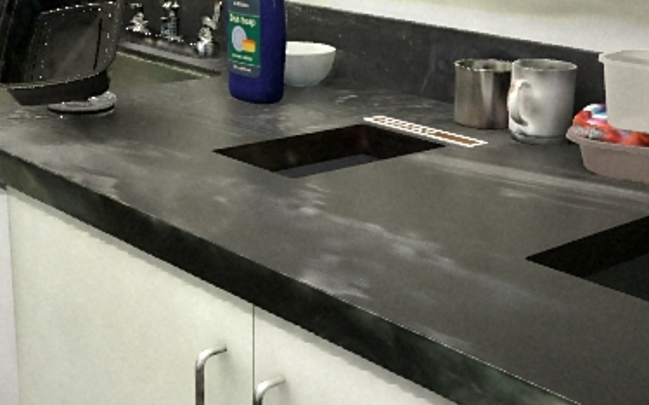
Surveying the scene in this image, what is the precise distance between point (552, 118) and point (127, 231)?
0.527 metres

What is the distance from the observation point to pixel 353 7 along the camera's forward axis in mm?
1634

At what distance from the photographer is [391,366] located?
2.546ft

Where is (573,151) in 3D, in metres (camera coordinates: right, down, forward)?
(0.292, -0.060, 1.255)

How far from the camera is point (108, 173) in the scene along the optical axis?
111.9 cm

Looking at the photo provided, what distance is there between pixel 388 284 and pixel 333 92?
0.754 metres

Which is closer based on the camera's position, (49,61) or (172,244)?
(172,244)

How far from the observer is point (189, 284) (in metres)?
0.975

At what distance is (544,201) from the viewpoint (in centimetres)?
105.7

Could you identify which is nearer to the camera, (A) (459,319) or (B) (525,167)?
(A) (459,319)

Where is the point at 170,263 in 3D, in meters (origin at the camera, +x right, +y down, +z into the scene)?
(-0.138, 0.055, 0.980)

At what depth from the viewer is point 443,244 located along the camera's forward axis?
92.7 centimetres

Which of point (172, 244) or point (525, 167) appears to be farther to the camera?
point (525, 167)

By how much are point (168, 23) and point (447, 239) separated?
41.51 inches

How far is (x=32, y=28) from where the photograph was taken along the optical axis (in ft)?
4.430

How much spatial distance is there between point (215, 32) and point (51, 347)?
32.34 inches

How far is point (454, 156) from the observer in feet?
3.998
